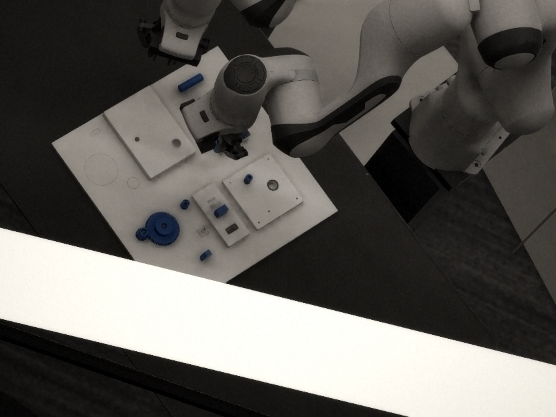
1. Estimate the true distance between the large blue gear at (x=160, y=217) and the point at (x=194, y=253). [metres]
Around 0.09 metres, point to point.
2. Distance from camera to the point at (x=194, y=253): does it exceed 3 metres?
Yes
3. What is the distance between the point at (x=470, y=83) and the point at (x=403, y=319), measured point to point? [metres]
Close to 0.45 metres.
